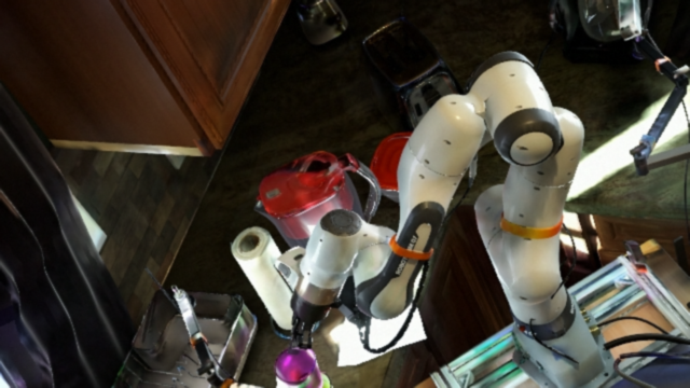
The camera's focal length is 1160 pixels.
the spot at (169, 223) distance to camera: 9 feet
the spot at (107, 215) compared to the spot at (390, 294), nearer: the spot at (390, 294)
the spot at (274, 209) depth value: 8 feet
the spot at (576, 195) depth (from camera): 8 feet
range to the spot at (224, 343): 8 feet
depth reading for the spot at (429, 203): 6 feet
